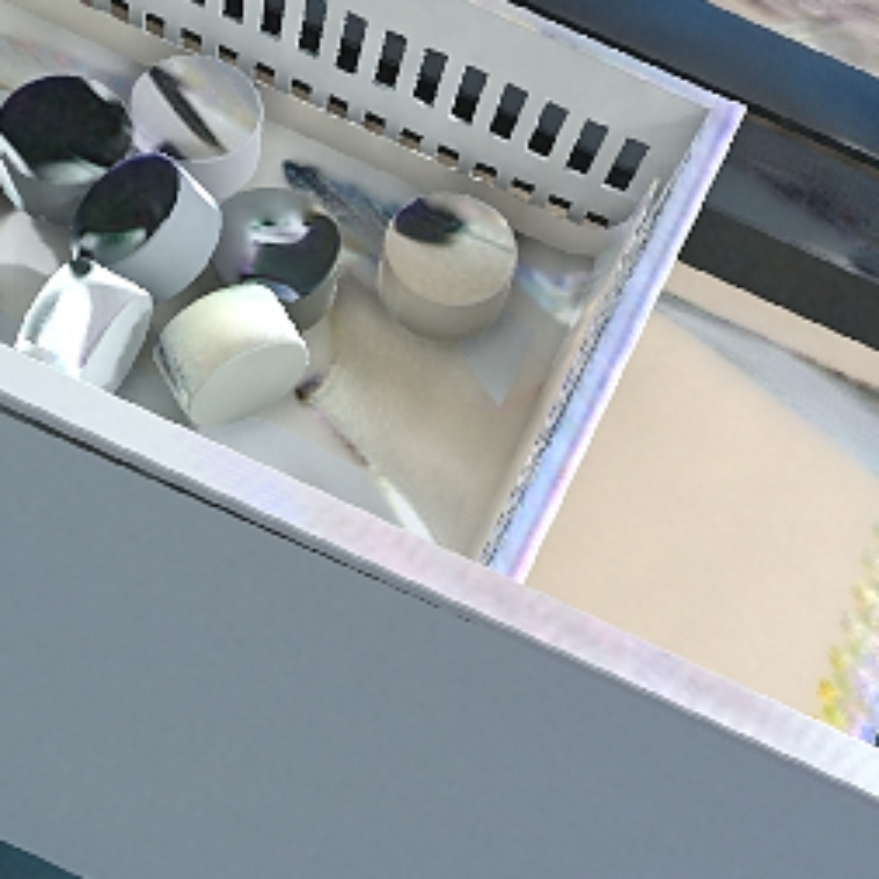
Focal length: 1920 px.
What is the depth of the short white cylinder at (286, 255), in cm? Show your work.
Physical span: about 5.3 cm
Endpoints: (222, 215), (336, 286)
Apparent span = sqrt((336 - 222)^2 + (286 - 215)^2) = 134 px
Depth = focal length * physical span / apparent span = 1920 * 5.3 / 134 = 75.9 cm
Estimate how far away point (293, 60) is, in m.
0.787
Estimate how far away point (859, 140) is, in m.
0.812
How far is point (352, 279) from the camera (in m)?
0.794
